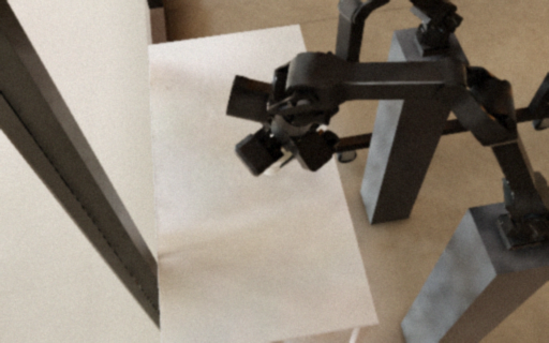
deeper object, the spot at column 353, row 185 vs the spot at column 300, row 214 = The spot at column 353, row 185.
the spot at column 175, row 291 depth value = 1.03 m.
range to the spot at column 152, row 104 = 1.27 m.
depth of the spot at column 472, row 29 = 2.40 m.
range to the spot at column 317, row 248 = 1.06 m.
